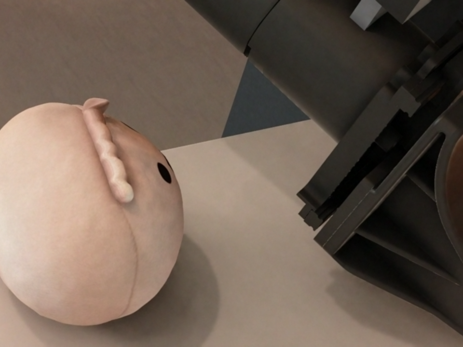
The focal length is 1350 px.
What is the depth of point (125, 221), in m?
0.509
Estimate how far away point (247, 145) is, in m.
0.646
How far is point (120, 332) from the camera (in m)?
0.561
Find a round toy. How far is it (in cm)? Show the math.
Position in the image: (94, 251)
Edges: (5, 284), (149, 140)
Size in pixels = sqrt((149 - 5)**2 + (284 - 140)**2) = 204 px
Physical size ~ 8.0 cm
Distance = focal length * physical size / size in pixels = 1350 * 8.0 / 204 = 52.9 cm
